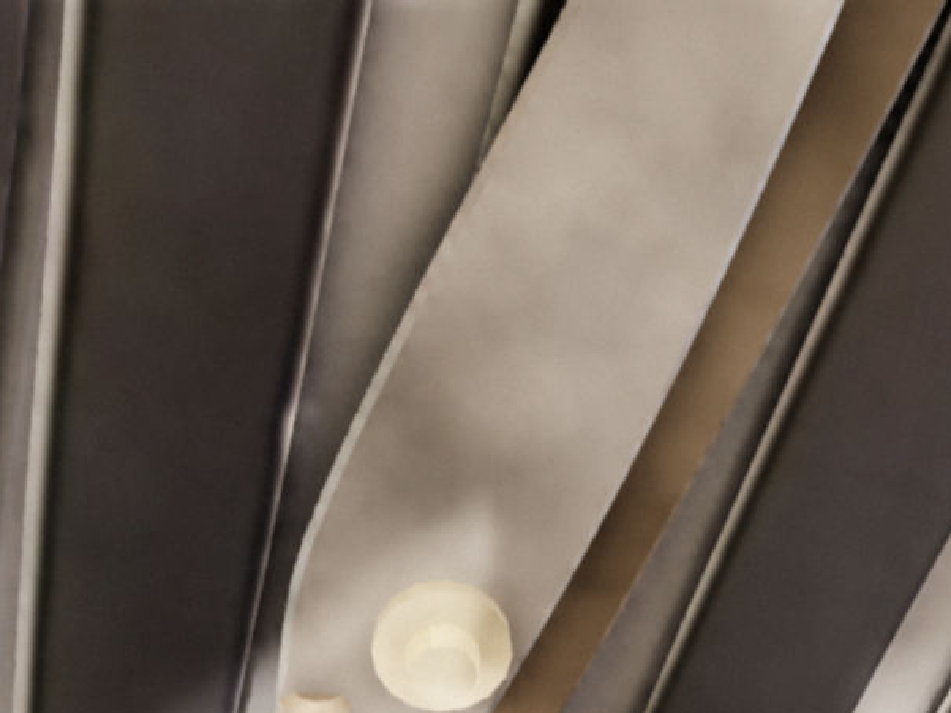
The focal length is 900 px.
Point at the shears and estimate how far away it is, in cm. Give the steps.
Location: (583, 470)
Edge pixels: (390, 341), (688, 488)
Apparent size = √((688 − 390)² + (488 − 341)²) = 332 px
True size ≈ 3.5 cm
Depth = focal length × true size / apparent size = 900 × 3.5 / 332 = 9.5 cm
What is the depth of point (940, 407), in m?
0.096
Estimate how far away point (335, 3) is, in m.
0.083
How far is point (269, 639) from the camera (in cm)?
11.2
